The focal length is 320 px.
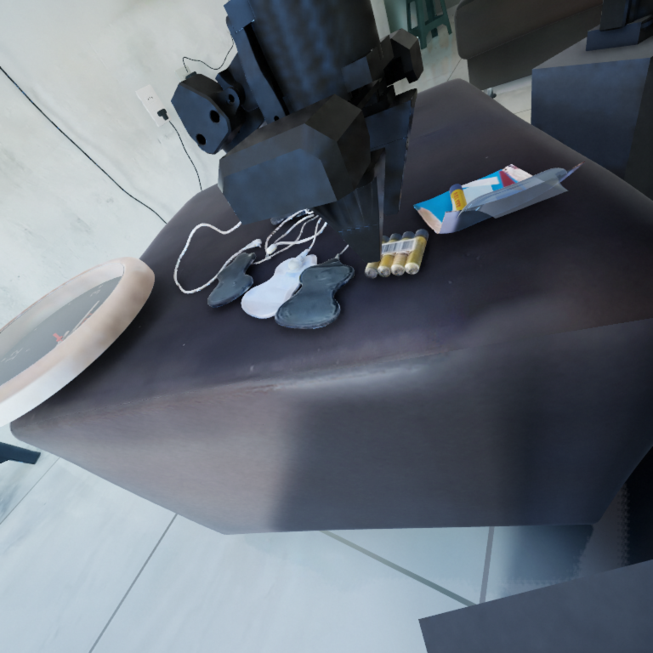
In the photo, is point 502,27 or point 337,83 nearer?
point 337,83

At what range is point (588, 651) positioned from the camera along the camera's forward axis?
3.58 inches

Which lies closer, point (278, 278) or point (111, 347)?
point (278, 278)

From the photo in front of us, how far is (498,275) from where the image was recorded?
0.202 metres

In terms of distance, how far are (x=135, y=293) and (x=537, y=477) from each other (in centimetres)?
45.6

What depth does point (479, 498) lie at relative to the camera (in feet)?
1.260

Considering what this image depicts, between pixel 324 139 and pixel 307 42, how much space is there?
0.226 feet

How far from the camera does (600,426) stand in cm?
24.8

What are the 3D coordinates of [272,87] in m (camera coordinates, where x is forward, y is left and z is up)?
(0.162, 0.027, 0.121)

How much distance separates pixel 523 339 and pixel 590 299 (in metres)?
0.041

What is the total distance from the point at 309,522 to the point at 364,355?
0.420m

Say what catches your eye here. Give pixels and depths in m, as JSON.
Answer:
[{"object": "dark plastic stool", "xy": [19, 451], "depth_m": 1.039}, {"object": "opened blister packaging", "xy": [513, 190], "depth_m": 0.184}, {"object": "wall clock", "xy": [67, 345], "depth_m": 0.284}]

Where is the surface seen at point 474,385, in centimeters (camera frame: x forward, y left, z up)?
(22.0, -10.2, -4.1)

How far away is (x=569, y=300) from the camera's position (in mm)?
184

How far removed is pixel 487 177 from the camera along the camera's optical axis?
0.894ft

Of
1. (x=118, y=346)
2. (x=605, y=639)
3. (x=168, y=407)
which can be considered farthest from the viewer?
(x=118, y=346)

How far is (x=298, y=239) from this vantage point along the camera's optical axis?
13.57 inches

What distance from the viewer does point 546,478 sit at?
327 millimetres
